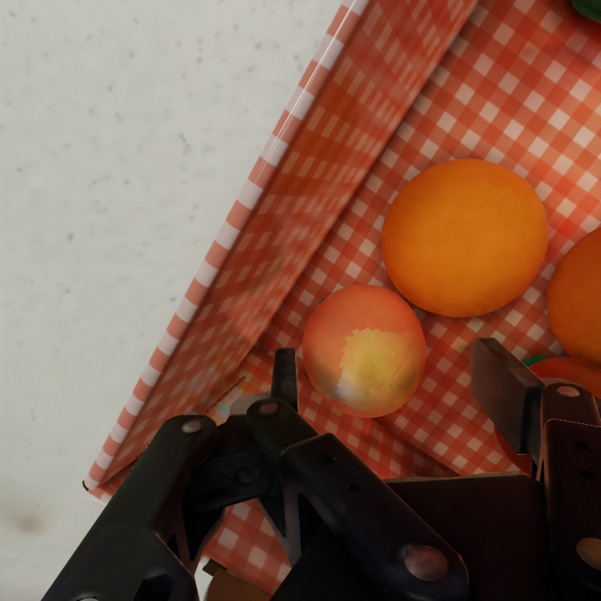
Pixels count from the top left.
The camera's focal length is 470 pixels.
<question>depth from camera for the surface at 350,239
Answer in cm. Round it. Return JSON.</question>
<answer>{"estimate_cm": 19}</answer>
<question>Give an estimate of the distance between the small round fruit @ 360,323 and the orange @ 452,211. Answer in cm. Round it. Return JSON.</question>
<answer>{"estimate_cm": 5}</answer>
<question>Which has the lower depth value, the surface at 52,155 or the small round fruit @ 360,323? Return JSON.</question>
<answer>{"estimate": "small round fruit @ 360,323"}</answer>
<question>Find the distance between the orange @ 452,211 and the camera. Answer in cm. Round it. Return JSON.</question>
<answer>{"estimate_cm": 15}</answer>
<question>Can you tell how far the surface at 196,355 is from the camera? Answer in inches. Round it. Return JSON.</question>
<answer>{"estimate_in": 5}</answer>
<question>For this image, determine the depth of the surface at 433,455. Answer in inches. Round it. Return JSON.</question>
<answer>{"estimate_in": 8}</answer>
